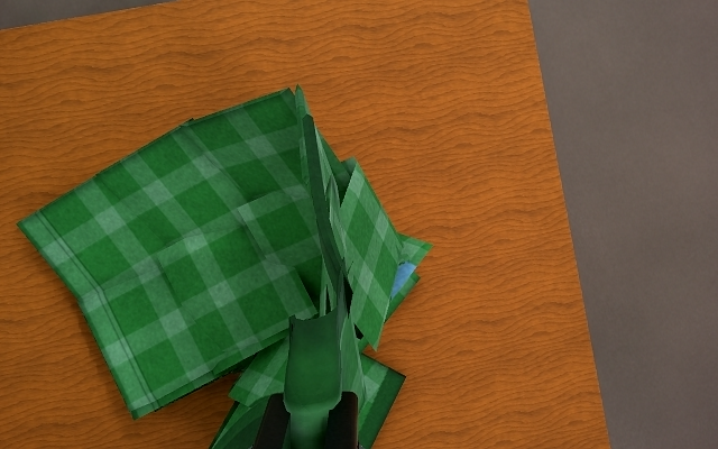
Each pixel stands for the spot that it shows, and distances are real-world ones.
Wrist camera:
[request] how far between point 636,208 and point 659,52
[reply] 0.154 m
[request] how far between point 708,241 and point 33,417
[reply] 0.629 m
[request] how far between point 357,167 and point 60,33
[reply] 0.236 m
